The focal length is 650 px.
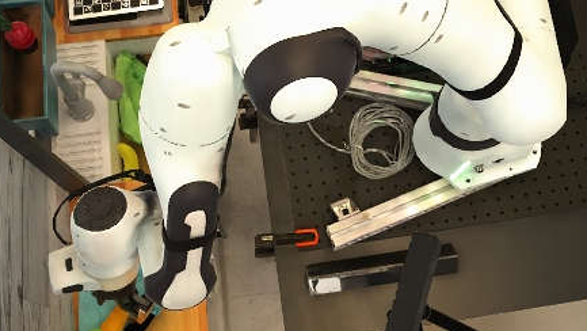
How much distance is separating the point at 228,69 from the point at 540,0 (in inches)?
16.03

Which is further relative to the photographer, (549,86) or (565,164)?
(565,164)

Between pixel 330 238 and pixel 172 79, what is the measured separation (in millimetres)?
538

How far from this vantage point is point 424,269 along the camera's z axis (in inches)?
32.72

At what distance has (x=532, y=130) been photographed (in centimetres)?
77.1

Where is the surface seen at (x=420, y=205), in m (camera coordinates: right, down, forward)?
(0.219, 0.069, 1.119)

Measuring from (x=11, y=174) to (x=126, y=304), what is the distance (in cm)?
28.0

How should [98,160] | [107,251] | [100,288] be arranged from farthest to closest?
[98,160]
[100,288]
[107,251]

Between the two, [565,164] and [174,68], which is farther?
[565,164]

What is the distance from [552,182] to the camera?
3.851ft

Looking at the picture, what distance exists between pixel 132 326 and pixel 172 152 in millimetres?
581

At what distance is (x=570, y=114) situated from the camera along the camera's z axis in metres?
1.215

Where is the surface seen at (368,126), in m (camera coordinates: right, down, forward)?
(0.138, -0.071, 1.205)

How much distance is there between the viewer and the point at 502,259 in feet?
3.750

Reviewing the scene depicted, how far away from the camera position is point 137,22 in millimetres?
1425

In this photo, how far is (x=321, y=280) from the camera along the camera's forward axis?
111.1cm

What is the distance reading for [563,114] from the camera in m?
0.772
